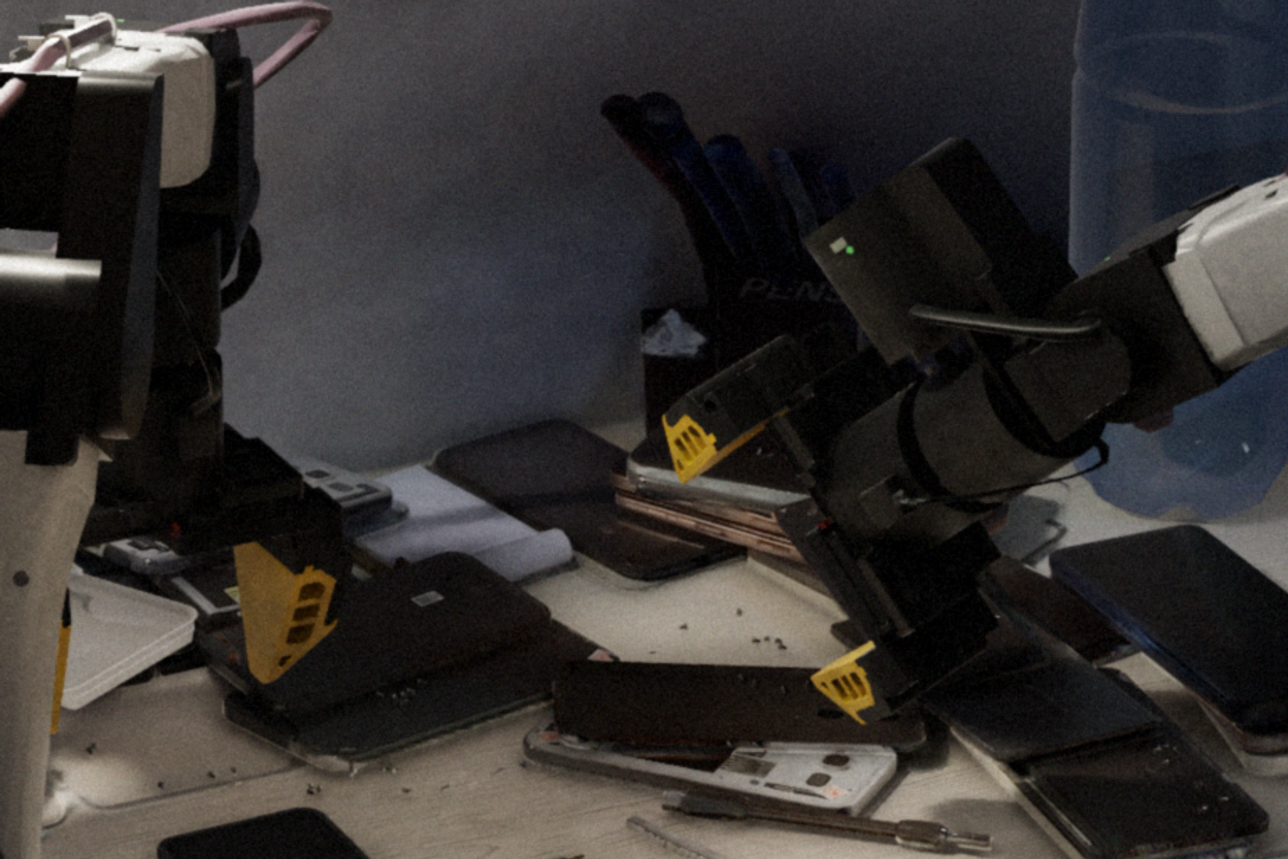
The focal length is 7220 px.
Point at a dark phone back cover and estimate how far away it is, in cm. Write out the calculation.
Position in the image: (717, 704)
Endpoints: (553, 700), (922, 711)
Apparent size = sqrt((922 - 553)**2 + (711 - 700)**2) = 369 px
Physical size ~ 15.1 cm
Depth = focal length * physical size / apparent size = 7220 * 15.1 / 369 = 295.5 cm
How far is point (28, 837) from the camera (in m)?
2.43
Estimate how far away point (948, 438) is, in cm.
271.1
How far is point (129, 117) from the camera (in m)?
2.45
